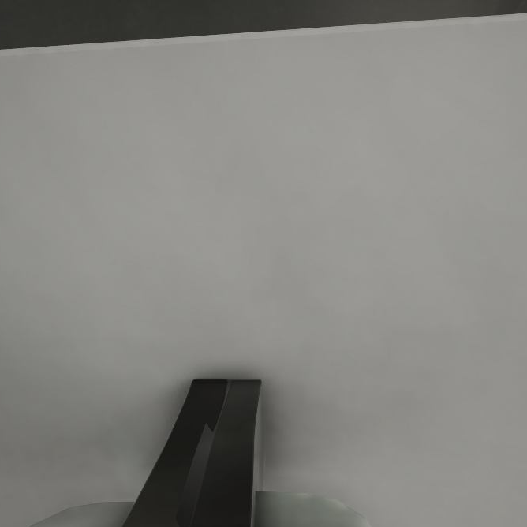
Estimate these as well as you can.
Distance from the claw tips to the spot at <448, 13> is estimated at 34 cm.
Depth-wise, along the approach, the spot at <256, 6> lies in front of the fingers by 27 cm.
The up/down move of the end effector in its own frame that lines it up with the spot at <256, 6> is 17 cm up.
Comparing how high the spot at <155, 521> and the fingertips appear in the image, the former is lower.
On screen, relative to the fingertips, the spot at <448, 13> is higher.
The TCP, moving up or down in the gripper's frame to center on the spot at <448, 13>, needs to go 17 cm up.
